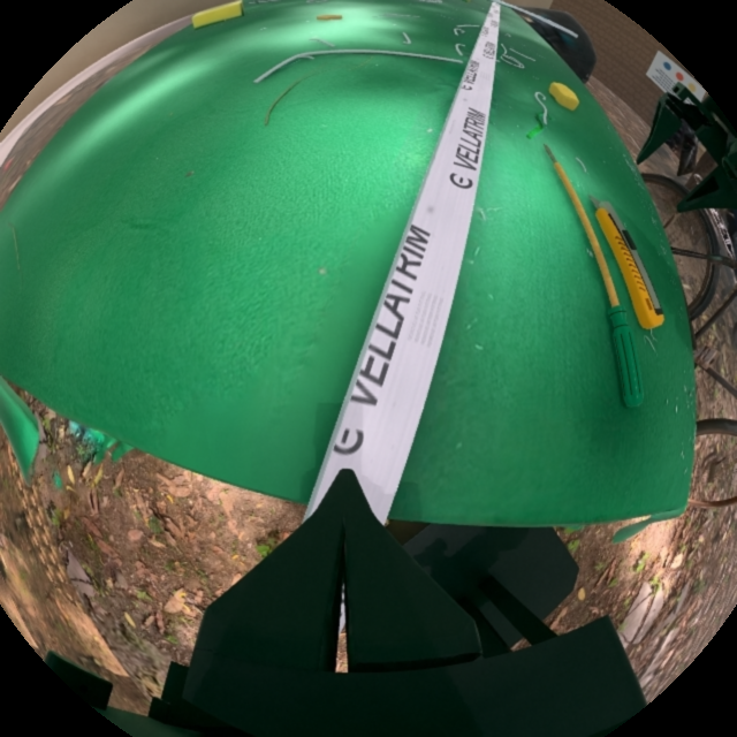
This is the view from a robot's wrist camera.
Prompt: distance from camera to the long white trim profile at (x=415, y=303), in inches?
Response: 6.3

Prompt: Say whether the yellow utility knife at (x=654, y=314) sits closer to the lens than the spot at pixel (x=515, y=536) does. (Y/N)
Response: Y

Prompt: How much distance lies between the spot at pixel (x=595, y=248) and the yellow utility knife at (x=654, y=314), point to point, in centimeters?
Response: 8.9

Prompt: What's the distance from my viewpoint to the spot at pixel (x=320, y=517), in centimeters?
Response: 6.7

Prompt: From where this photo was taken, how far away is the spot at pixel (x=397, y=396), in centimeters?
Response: 15.0

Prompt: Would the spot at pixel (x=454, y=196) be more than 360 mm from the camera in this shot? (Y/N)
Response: N

